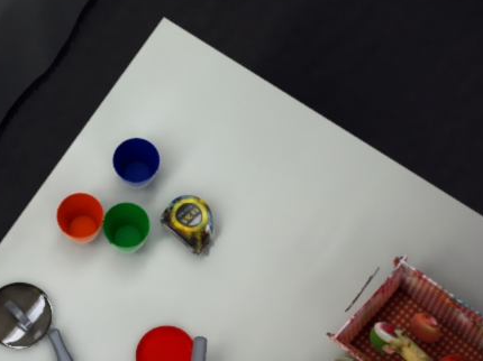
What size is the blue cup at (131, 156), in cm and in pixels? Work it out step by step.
Actual span ~ 8.1 cm
Opposite edges: (119, 144), (153, 178)
Span in the image = sqrt((153 - 119)**2 + (178 - 144)**2) = 48 px
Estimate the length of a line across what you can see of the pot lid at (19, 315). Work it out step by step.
Actual span ~ 11.2 cm
Opposite edges: (19, 282), (19, 348)
Span in the image = 348 - 282 = 66 px
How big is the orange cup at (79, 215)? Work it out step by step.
Actual span ~ 8.1 cm
Opposite edges: (69, 237), (90, 195)
Span in the image = sqrt((90 - 69)**2 + (237 - 195)**2) = 47 px
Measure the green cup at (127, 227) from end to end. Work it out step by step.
Actual span ~ 8.1 cm
Opposite edges: (109, 209), (143, 243)
Span in the image = sqrt((143 - 109)**2 + (243 - 209)**2) = 48 px
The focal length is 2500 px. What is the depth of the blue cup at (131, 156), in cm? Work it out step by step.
Distance from the camera = focal length * actual span / span in the image = 2500 * 8.1 / 48 = 421.9 cm
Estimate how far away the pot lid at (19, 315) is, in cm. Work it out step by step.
Distance from the camera = focal length * actual span / span in the image = 2500 * 11.2 / 66 = 424.2 cm
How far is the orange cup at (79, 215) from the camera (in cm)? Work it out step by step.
Distance from the camera = focal length * actual span / span in the image = 2500 * 8.1 / 47 = 430.9 cm
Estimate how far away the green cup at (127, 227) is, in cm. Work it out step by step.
Distance from the camera = focal length * actual span / span in the image = 2500 * 8.1 / 48 = 421.9 cm
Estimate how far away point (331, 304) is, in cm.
412.3
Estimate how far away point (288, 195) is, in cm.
418.7
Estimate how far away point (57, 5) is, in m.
4.81
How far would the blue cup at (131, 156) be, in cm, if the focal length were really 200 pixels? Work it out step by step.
Distance from the camera = focal length * actual span / span in the image = 200 * 8.1 / 48 = 33.8 cm
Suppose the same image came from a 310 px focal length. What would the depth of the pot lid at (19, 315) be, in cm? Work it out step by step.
Distance from the camera = focal length * actual span / span in the image = 310 * 11.2 / 66 = 52.6 cm
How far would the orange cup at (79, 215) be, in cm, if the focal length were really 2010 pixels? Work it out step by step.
Distance from the camera = focal length * actual span / span in the image = 2010 * 8.1 / 47 = 346.4 cm
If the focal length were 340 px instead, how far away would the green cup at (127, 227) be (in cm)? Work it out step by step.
Distance from the camera = focal length * actual span / span in the image = 340 * 8.1 / 48 = 57.4 cm
